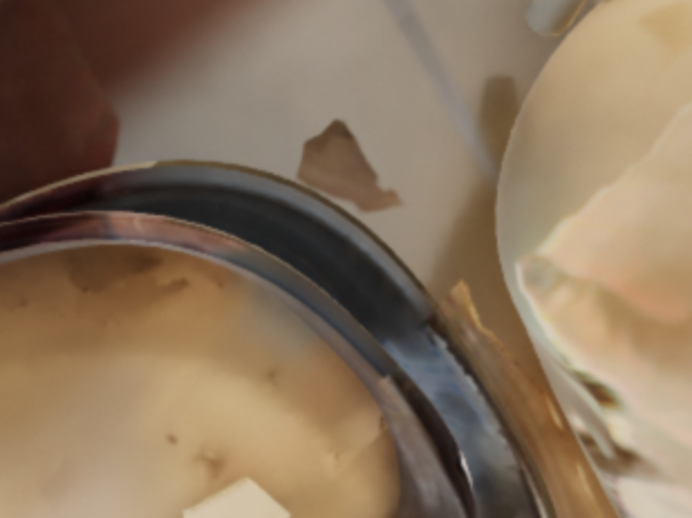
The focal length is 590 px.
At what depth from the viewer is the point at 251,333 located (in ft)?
0.722

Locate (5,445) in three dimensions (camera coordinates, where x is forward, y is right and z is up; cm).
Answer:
(19.8, -12.3, -6.7)

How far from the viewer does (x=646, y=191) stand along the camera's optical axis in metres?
0.139

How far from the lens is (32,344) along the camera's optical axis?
198 millimetres

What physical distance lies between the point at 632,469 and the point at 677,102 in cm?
12.9

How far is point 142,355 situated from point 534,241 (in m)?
0.138

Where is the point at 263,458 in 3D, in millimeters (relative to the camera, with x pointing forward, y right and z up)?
(227, -34, -80)

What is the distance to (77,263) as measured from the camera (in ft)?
0.654

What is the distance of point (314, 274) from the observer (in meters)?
0.333

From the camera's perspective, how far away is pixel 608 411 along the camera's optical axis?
0.630 ft

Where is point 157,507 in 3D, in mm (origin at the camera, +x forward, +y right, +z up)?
(218, -74, -98)

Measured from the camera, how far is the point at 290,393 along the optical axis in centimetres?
22.7

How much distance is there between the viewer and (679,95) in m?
0.137

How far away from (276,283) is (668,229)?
10.2 centimetres

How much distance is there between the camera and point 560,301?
0.164 meters
